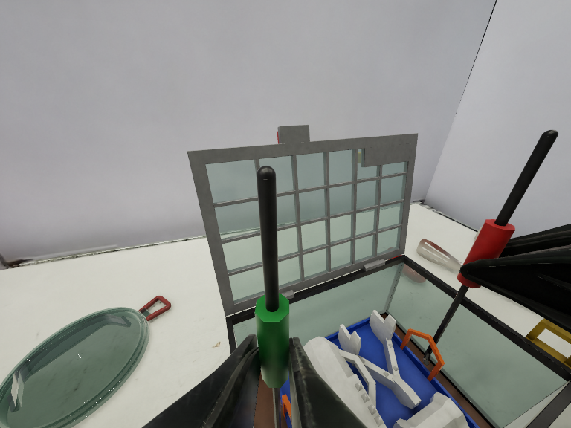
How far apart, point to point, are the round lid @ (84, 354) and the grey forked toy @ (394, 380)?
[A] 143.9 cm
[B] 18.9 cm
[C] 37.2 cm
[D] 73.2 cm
[C] 37.2 cm
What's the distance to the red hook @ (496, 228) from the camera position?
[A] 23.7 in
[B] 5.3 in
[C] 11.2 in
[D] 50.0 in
[B] 5.3 in
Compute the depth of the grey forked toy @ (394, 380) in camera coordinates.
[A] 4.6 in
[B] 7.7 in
[B] 7.7 in
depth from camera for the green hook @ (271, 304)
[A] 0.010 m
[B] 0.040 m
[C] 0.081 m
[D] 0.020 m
[C] 0.081 m
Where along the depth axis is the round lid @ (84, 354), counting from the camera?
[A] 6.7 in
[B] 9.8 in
[B] 9.8 in
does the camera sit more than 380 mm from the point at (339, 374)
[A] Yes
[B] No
[B] No
